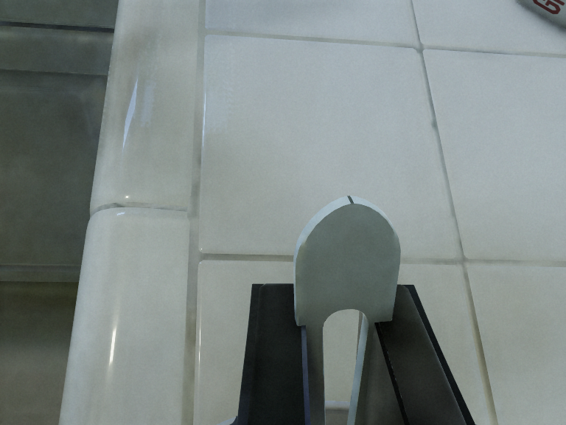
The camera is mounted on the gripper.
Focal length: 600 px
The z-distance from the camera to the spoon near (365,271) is 0.07 m.
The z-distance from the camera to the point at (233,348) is 0.21 m.
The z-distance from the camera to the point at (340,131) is 0.26 m.
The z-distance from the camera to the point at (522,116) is 0.27 m.
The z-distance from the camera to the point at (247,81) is 0.26 m.
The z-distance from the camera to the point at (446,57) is 0.29 m.
